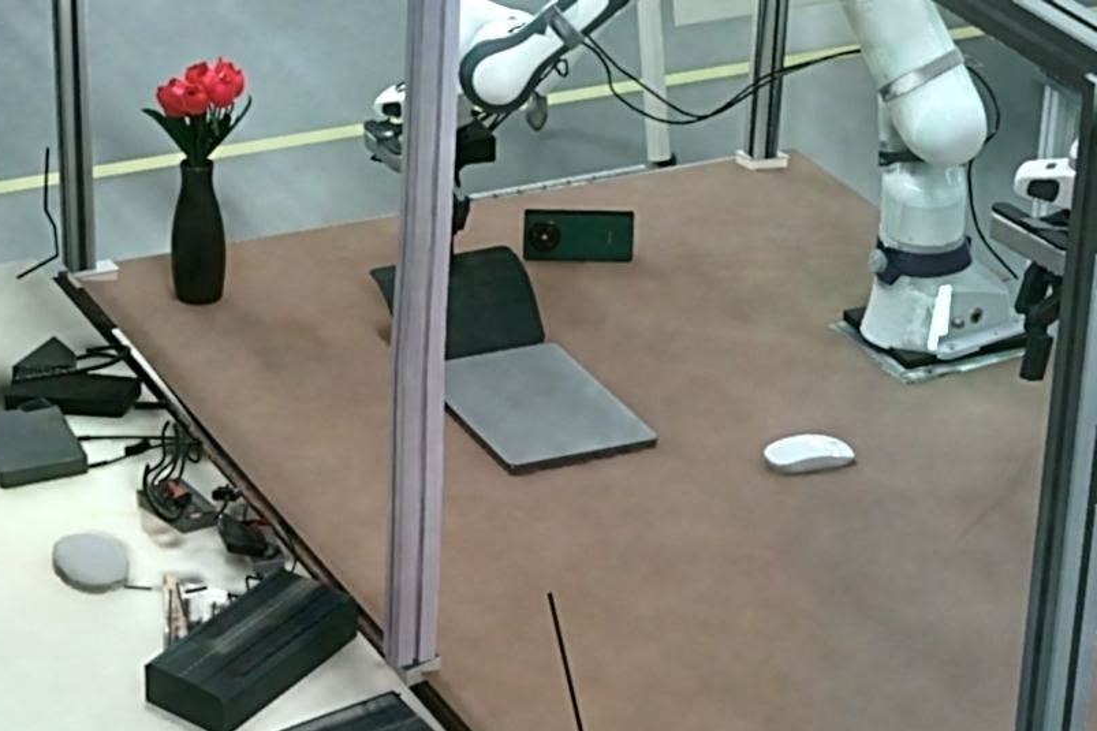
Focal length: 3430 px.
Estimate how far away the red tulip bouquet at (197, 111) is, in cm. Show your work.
True span: about 13.6 cm
Endpoints: (170, 136), (241, 72)
Apparent span = sqrt((241 - 170)^2 + (136 - 72)^2) = 96 px
Depth = focal length * true span / apparent span = 3430 * 13.6 / 96 = 485.9 cm
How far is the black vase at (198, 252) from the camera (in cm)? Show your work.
True span: about 19.9 cm
Endpoints: (198, 168), (198, 305)
Apparent span = 305 - 168 = 137 px
Depth = focal length * true span / apparent span = 3430 * 19.9 / 137 = 498.2 cm
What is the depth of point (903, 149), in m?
4.54
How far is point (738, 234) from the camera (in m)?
4.98
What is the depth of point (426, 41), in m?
3.51
